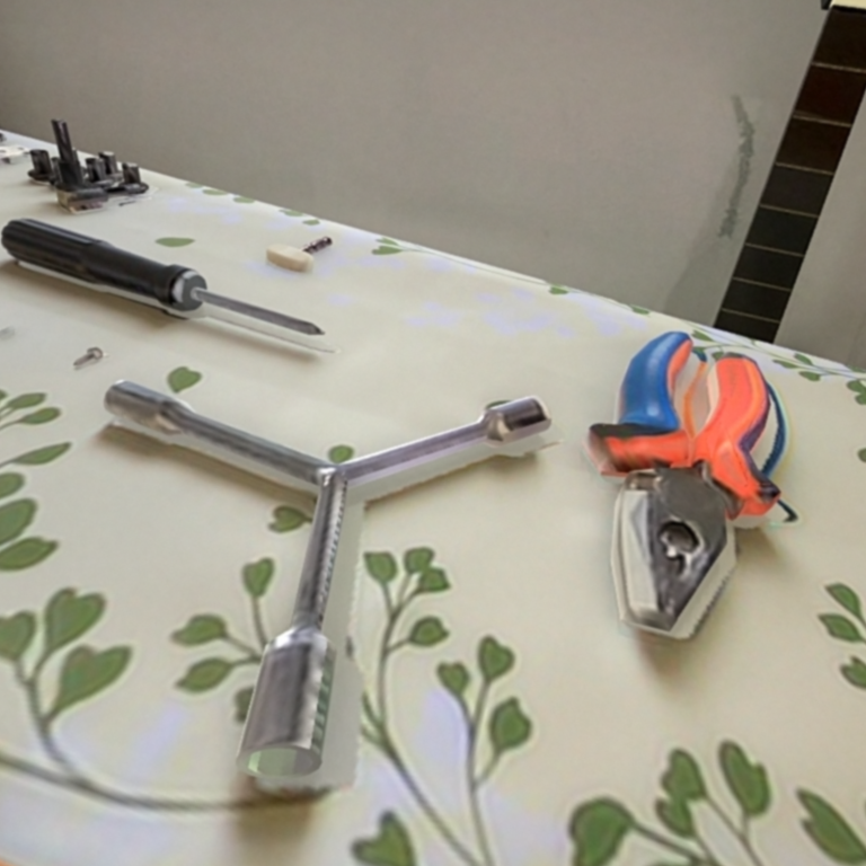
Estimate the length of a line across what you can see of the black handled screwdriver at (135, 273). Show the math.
Real size ≈ 13.2 cm
Opposite edges: (1, 232), (324, 333)
Apparent size = √((324 − 1)² + (333 − 232)²) = 338 px
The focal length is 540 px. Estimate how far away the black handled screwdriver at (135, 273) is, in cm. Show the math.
Distance from the camera = focal length × real size ÷ apparent size = 540 × 13.2 ÷ 338 = 21.1 cm
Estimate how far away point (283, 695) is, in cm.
9.5
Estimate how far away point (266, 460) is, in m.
0.15
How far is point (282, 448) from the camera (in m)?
0.15
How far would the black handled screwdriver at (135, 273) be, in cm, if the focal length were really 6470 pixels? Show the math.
Distance from the camera = focal length × real size ÷ apparent size = 6470 × 13.2 ÷ 338 = 252.7 cm
